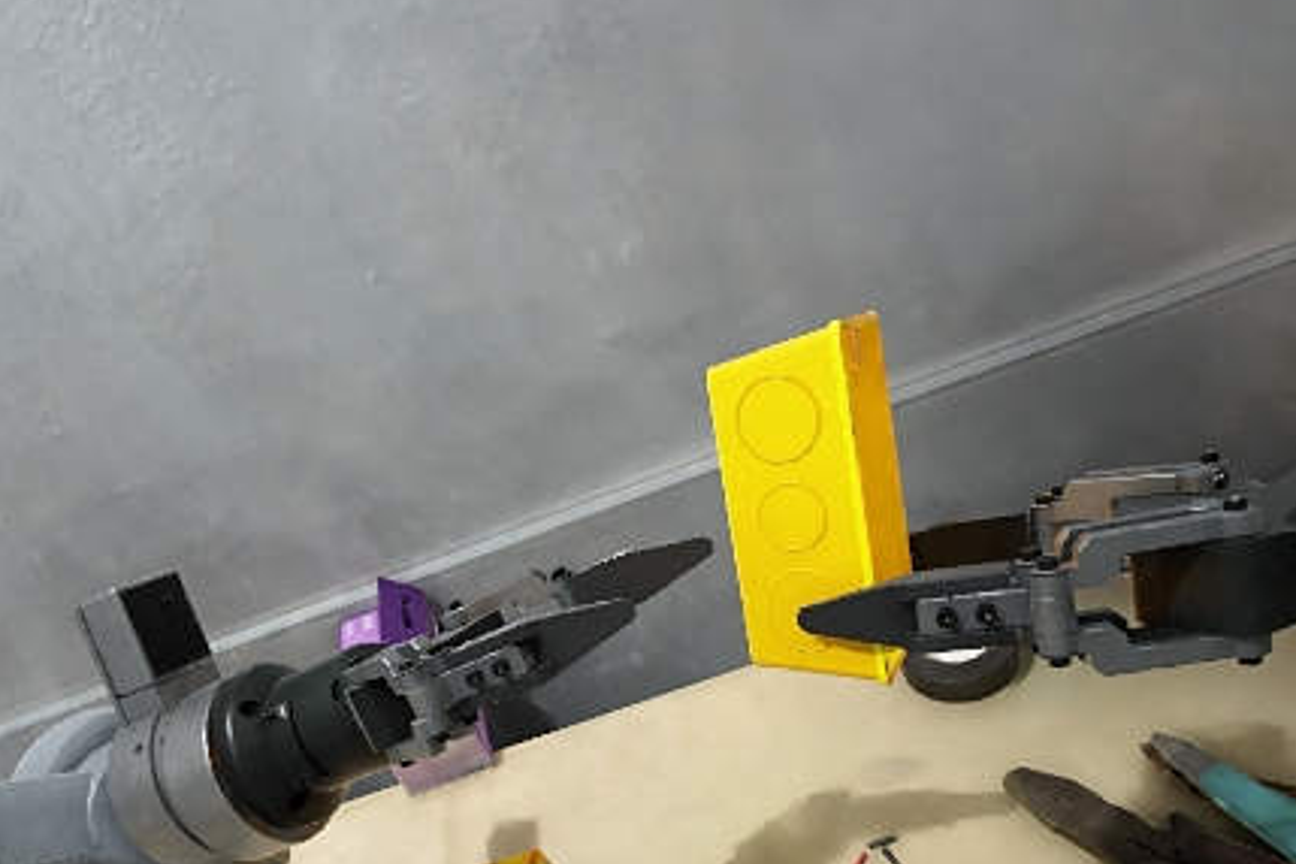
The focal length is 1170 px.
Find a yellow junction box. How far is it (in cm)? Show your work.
Position in the image: (789, 490)
Endpoints: (791, 340), (836, 676)
Size in the image = sqrt((836 - 791)**2 + (676 - 340)**2) = 339 px
True size ~ 9.8 cm
Distance = focal length * true size / size in the image = 1170 * 9.8 / 339 = 33.8 cm
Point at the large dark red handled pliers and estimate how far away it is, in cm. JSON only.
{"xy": [1092, 826], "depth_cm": 55.9}
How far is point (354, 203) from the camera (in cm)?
58.4
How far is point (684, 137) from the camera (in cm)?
58.1
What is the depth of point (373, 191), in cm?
58.1
